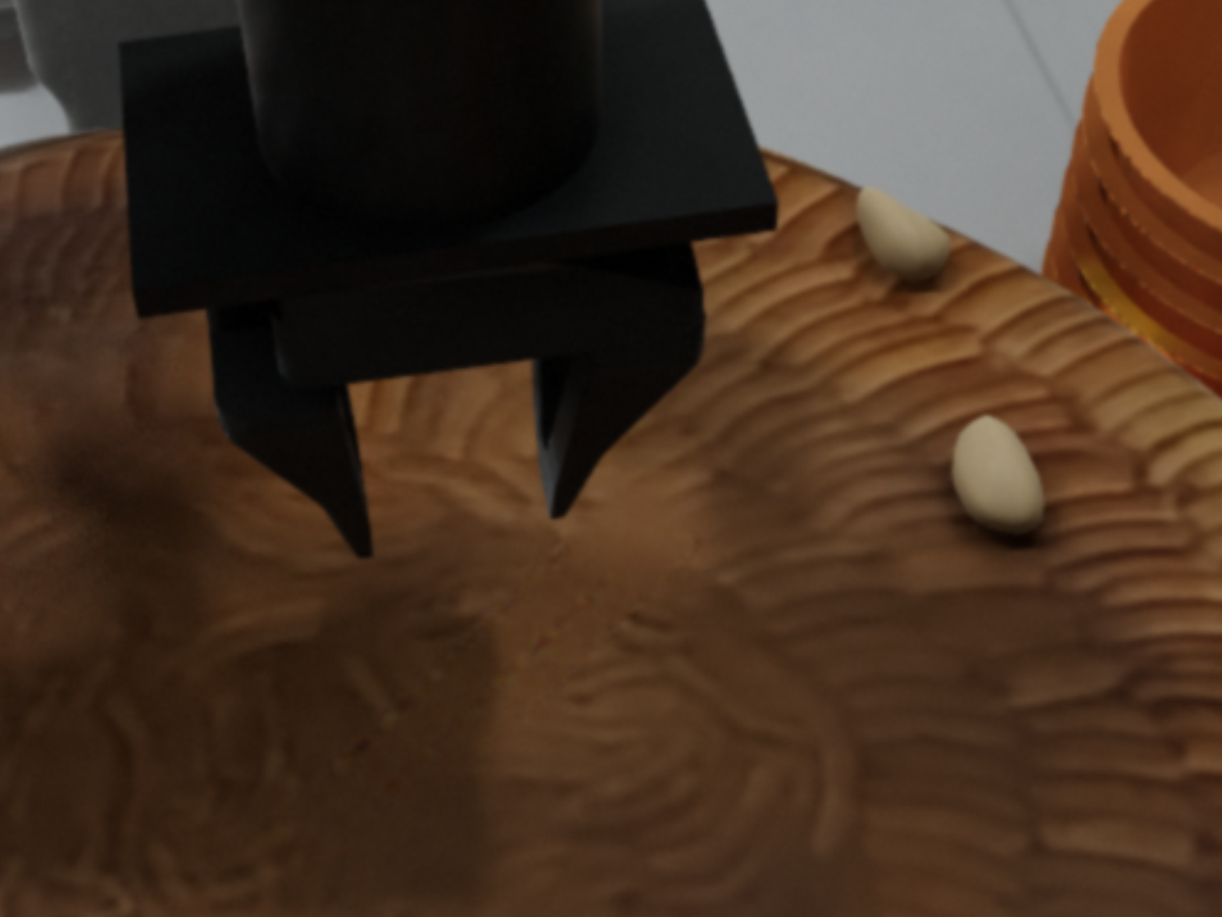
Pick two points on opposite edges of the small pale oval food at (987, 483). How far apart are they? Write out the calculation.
True size ~ 1.7 cm
Edges: (959, 497), (1032, 461)
Size in pixels = sqrt((1032 - 959)**2 + (497 - 461)**2) = 81 px
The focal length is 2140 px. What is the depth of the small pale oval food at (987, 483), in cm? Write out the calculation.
Depth = focal length * true size / size in pixels = 2140 * 1.7 / 81 = 44.9 cm
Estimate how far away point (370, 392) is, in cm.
51.0
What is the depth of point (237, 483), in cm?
49.4
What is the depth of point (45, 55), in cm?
81.1
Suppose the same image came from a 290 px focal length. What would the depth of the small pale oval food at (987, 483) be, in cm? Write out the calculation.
Depth = focal length * true size / size in pixels = 290 * 1.7 / 81 = 6.1 cm
